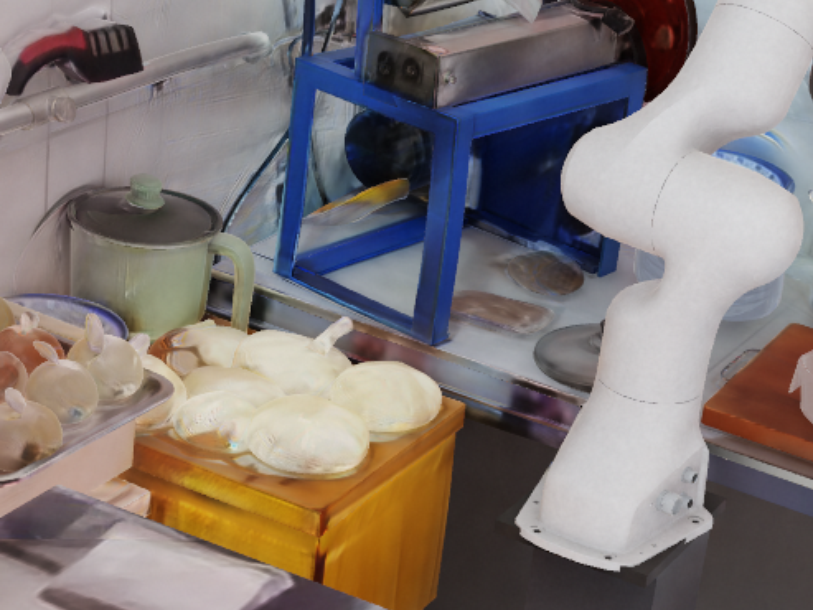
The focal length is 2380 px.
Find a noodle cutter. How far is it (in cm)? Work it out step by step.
Position in the image: (545, 68)
Edges: (293, 67), (636, 24)
Size in the image = sqrt((636 - 293)**2 + (67 - 24)**2) = 346 px
Physical size ~ 41.2 cm
Distance = focal length * physical size / size in the image = 2380 * 41.2 / 346 = 283.4 cm
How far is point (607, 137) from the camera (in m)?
2.339
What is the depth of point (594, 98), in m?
2.858
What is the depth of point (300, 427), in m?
2.518
